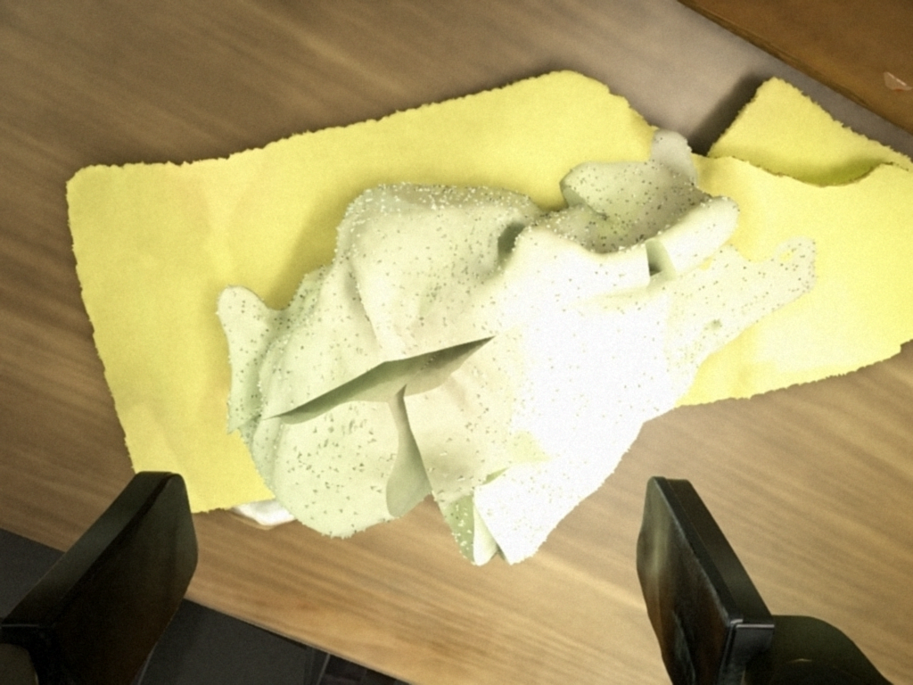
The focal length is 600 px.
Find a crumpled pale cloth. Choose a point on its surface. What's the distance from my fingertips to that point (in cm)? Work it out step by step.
Where the fingertips would meet: at (418, 479), depth: about 12.5 cm
Crumpled pale cloth: at (416, 393), depth: about 17.7 cm
Ahead = object depth - fingertip depth = 17.7 - 12.5 = 5.2 cm
Right of the fingertips: about -0.4 cm
Down from the fingertips: about -1.3 cm
Distance = sqrt(ahead^2 + right^2 + down^2) = sqrt(5.2^2 + (-0.4)^2 + (-1.3)^2) = 5.4 cm
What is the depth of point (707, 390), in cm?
28.3
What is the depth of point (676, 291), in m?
0.21
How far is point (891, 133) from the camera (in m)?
0.25
